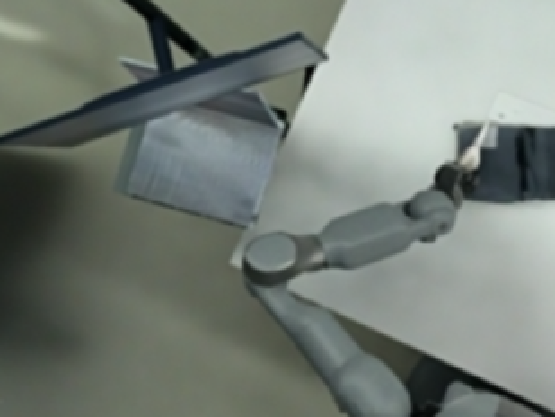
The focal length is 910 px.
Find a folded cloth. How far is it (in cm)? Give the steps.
Pixel: (536, 162)
Opposite edges: (530, 125), (530, 200)
Apparent span = 200 - 125 = 75 px
True span ≈ 17.9 cm
Distance = focal length · true span / apparent span = 910 · 17.9 / 75 = 217.2 cm
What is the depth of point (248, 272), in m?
1.703
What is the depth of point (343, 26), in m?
2.281
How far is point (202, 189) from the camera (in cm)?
214.1
